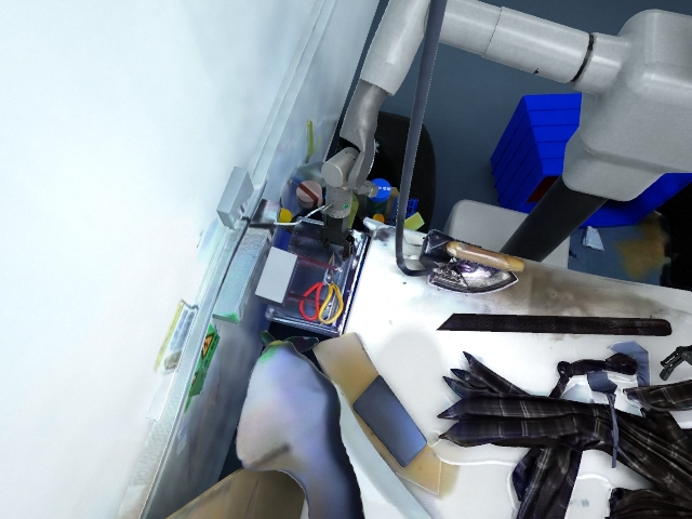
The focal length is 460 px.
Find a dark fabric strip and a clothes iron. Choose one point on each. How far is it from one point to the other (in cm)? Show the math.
Dark fabric strip: at (487, 325), depth ≈ 112.7 cm
Clothes iron: at (460, 270), depth ≈ 114.7 cm
Offset across the image ≈ 14.9 cm
Depth offset = 114.7 - 112.7 = 2.0 cm
Straight-line distance = sqrt(offset across the image^2 + depth offset^2) = sqrt(14.9^2 + 2.0^2) = 15.0 cm
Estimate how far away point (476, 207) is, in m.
1.872
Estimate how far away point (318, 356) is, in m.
1.093
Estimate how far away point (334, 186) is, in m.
0.946
